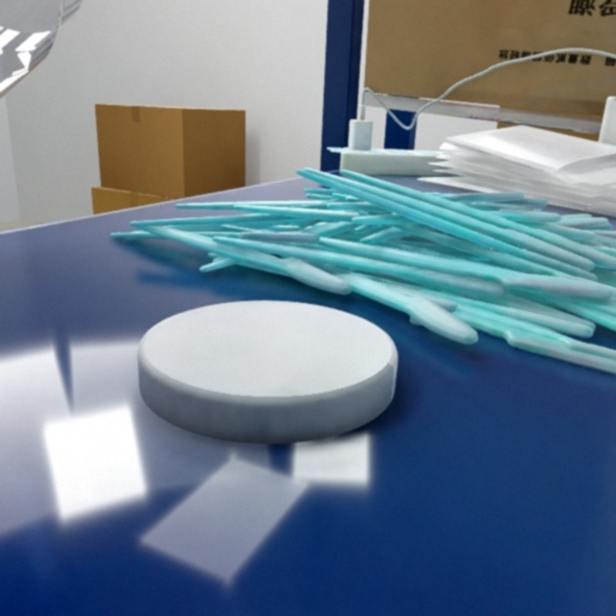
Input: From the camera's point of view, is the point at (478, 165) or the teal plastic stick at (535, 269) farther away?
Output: point at (478, 165)
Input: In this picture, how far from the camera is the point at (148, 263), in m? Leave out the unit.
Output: 0.313
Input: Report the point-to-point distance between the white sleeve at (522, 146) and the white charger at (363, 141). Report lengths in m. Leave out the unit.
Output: 0.252
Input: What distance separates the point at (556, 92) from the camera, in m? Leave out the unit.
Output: 0.707
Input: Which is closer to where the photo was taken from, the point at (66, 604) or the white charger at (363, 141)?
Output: point at (66, 604)
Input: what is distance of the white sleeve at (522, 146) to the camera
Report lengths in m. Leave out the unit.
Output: 0.611
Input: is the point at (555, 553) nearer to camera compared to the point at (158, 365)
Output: yes
